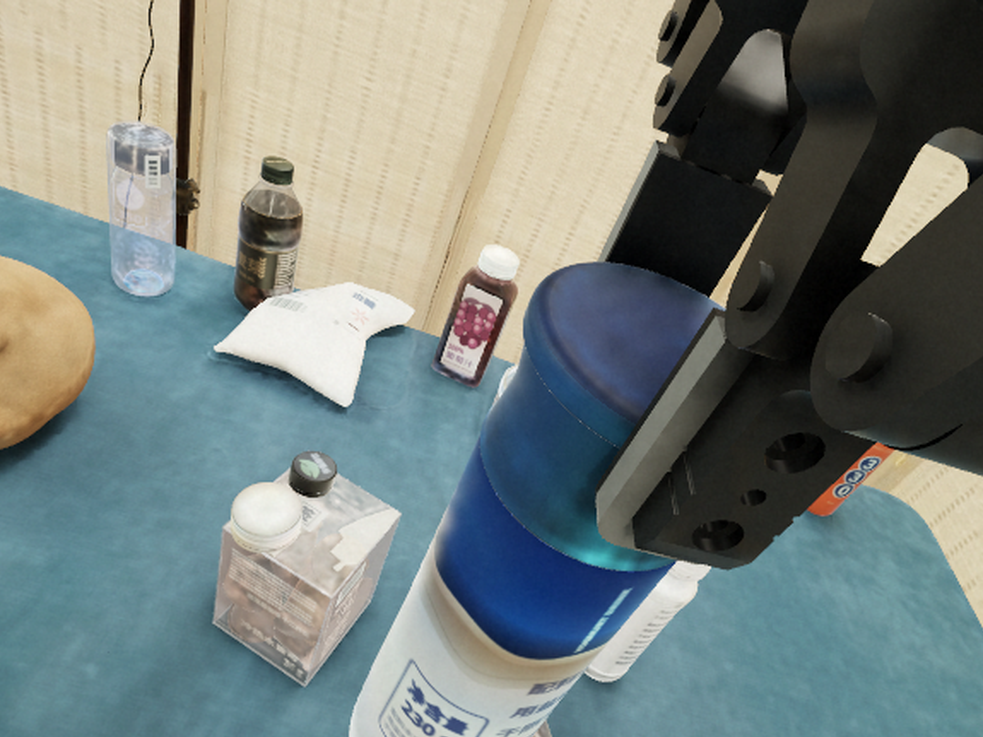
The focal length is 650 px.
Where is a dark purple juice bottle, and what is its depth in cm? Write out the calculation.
Position in the image: (493, 298)
Edge pixels: (448, 315), (500, 336)
Size in the image = sqrt((500 - 448)^2 + (336 - 315)^2) = 56 px
Real size ≈ 6.1 cm
Depth = focal length * real size / size in the image = 650 * 6.1 / 56 = 70.8 cm
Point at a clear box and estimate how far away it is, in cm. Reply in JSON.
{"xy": [337, 563], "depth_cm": 40.4}
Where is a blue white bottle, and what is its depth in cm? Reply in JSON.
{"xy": [513, 635], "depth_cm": 12.7}
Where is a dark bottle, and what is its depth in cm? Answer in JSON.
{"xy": [281, 228], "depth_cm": 65.7}
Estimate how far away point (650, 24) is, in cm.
103.3
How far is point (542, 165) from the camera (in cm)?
119.1
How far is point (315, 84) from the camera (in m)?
1.166
